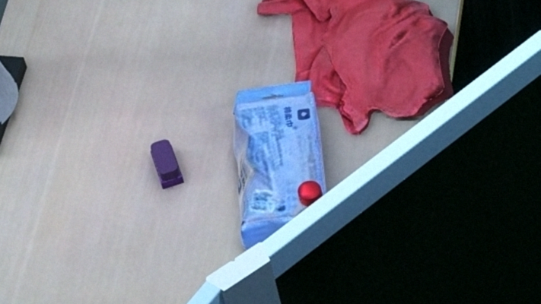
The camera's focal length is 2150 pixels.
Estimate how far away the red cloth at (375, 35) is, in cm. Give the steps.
Physical span ≈ 21.9 cm
Endpoints: (295, 79), (429, 7)
Span in the image = √((429 − 295)² + (79 − 7)²) = 152 px
Distance from the camera = focal length × physical span ÷ span in the image = 2150 × 21.9 ÷ 152 = 309.8 cm
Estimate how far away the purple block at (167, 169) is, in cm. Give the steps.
Physical span ≈ 6.9 cm
Endpoints: (158, 140), (173, 186)
Span in the image = √((173 − 158)² + (186 − 140)²) = 48 px
Distance from the camera = focal length × physical span ÷ span in the image = 2150 × 6.9 ÷ 48 = 309.1 cm
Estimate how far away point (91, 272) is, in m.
2.952
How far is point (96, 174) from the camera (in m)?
3.061
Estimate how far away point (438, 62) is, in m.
3.011
